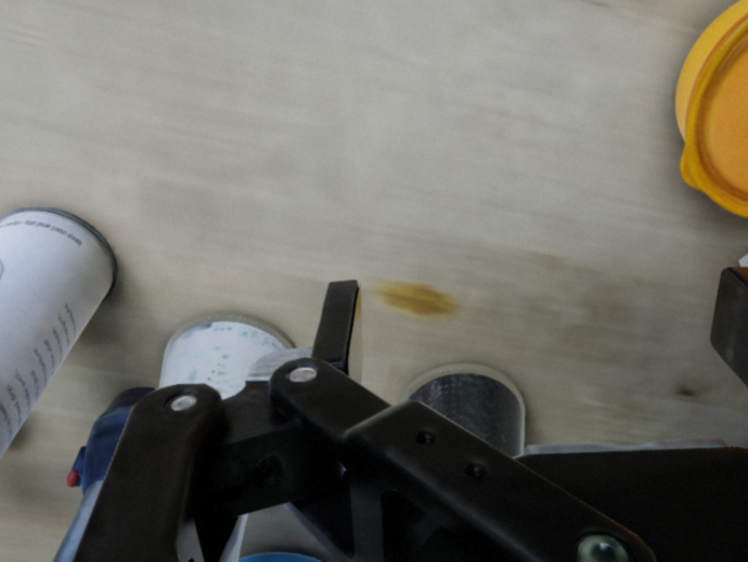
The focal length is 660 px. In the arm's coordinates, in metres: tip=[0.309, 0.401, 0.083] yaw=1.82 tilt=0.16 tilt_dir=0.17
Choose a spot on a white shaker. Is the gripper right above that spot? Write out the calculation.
White shaker: at (52, 269)
Going straight down, the gripper lands at: (483, 145)
Offset right in the picture ≈ -0.158 m
Offset up in the picture ≈ -0.030 m
Picture right, in the arm's axes = (cos(yaw), sin(yaw)) = (cos(1.82), sin(1.82)) = (-0.247, 0.969)
Picture up, in the arm's axes = (-sin(yaw), cos(yaw)) = (-0.969, -0.247)
Move = offset right · picture right + offset up · picture up = -0.158 · (-0.247, 0.969) + (-0.030) · (-0.969, -0.247) = (0.068, -0.146) m
Goal = tip + move = (0.309, 0.401) + (0.068, -0.146) = (0.377, 0.255) m
Distance to move = √(0.068² + (-0.146)²) = 0.161 m
Lined up (within 0.02 m)? 0.161 ≥ 0.02, so no
